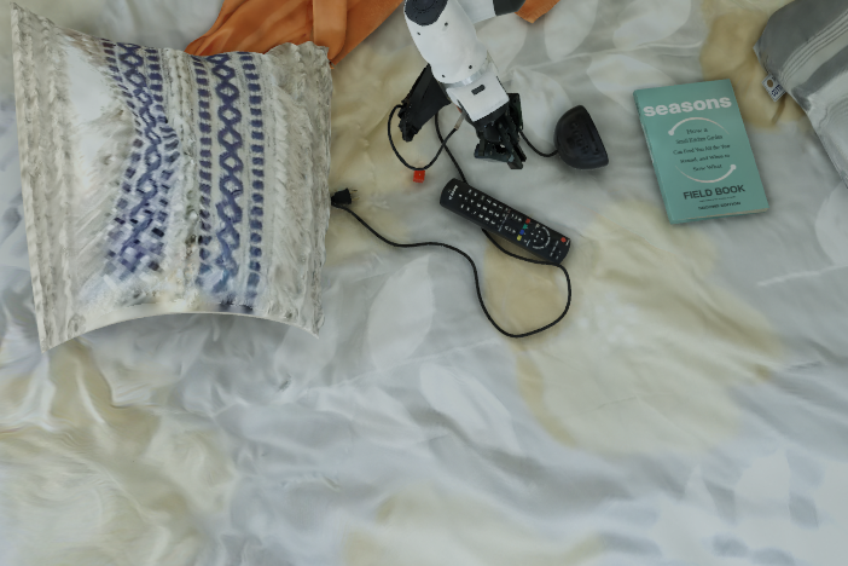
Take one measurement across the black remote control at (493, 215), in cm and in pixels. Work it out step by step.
True size ≈ 21.5 cm
Edge pixels: (443, 189), (566, 254)
Size in pixels = √((566 - 443)² + (254 - 189)²) = 139 px
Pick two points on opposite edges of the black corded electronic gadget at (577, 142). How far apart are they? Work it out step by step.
True size ≈ 9.7 cm
Edge pixels: (563, 113), (591, 169)
Size in pixels = √((591 - 563)² + (169 - 113)²) = 63 px
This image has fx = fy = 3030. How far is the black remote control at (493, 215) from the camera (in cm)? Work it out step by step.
Depth = focal length × true size / size in pixels = 3030 × 21.5 / 139 = 468.7 cm
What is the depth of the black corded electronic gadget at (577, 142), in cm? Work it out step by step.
Depth = focal length × true size / size in pixels = 3030 × 9.7 / 63 = 466.5 cm
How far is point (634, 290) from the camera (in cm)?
467.7
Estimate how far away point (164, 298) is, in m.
4.426
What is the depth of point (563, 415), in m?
4.575
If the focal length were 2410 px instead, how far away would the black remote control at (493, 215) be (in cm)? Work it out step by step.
Depth = focal length × true size / size in pixels = 2410 × 21.5 / 139 = 372.8 cm
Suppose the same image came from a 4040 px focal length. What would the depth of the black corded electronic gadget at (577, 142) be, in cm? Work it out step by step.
Depth = focal length × true size / size in pixels = 4040 × 9.7 / 63 = 622.0 cm
